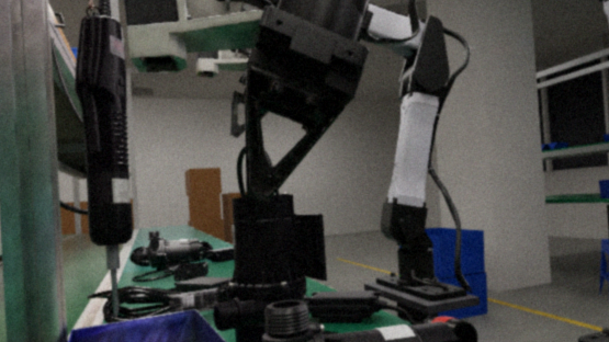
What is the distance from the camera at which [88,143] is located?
430 mm

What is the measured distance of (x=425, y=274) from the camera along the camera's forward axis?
2.569 feet

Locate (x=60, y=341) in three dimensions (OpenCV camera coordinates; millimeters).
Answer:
(-214, 151, 436)

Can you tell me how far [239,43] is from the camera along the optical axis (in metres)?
0.327

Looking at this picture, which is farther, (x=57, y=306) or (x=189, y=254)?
(x=189, y=254)

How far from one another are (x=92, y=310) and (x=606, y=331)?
810 millimetres

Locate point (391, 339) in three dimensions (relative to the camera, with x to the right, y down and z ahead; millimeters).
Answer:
(57, 111, 304)

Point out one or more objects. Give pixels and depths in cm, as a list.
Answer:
- black pump (179, 251): 131.1 cm

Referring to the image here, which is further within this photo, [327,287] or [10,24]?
[327,287]

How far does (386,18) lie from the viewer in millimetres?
813

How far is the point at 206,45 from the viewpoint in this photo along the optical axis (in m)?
0.321

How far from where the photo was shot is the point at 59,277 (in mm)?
450

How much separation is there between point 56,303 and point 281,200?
0.219 m

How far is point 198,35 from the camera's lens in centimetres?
30.2

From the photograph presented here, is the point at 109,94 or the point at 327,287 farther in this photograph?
the point at 327,287

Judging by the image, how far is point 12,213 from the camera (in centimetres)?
43.1

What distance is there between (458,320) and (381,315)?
20.9 centimetres

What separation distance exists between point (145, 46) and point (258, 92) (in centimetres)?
7.0
